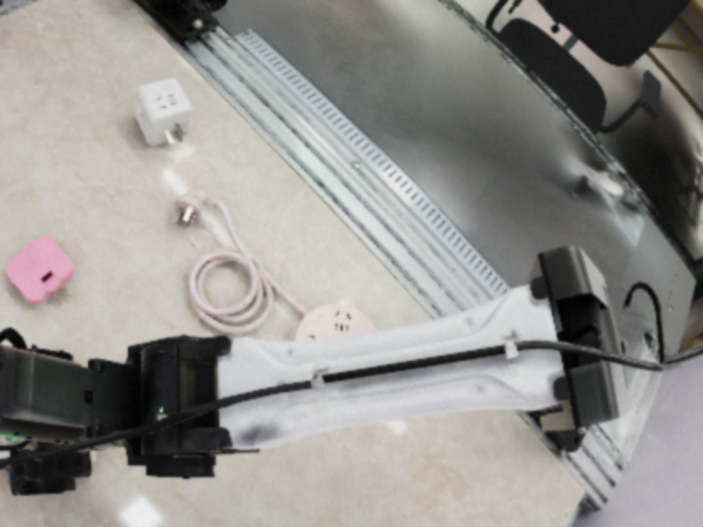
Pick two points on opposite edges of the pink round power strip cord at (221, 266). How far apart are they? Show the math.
Actual span ≈ 7.9 cm
Edges: (187, 292), (245, 249)
Span in pixels = sqrt((245 - 187)^2 + (292 - 249)^2) = 72 px
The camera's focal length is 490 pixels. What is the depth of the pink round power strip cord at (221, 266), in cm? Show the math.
Distance = focal length * actual span / span in pixels = 490 * 7.9 / 72 = 53.8 cm
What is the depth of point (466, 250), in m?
0.646
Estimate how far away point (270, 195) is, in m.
0.610
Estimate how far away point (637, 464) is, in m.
0.524
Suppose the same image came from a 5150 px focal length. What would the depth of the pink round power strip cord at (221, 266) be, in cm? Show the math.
Distance = focal length * actual span / span in pixels = 5150 * 7.9 / 72 = 565.1 cm
